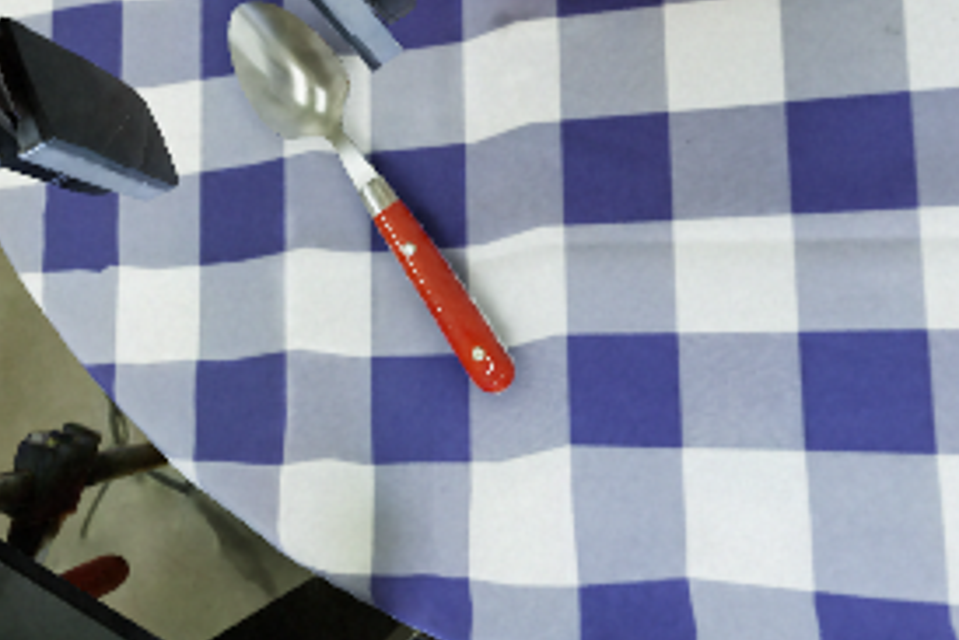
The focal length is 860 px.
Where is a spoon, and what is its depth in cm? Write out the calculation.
Location: (278, 78)
Edges: (237, 10), (503, 343)
Size in pixels = √((503 − 237)² + (343 − 10)²) = 426 px
Physical size ≈ 17.9 cm
Depth = focal length × physical size ÷ size in pixels = 860 × 17.9 ÷ 426 = 36.1 cm
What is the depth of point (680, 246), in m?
0.324
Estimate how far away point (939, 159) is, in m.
0.301
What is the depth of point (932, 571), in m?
0.289
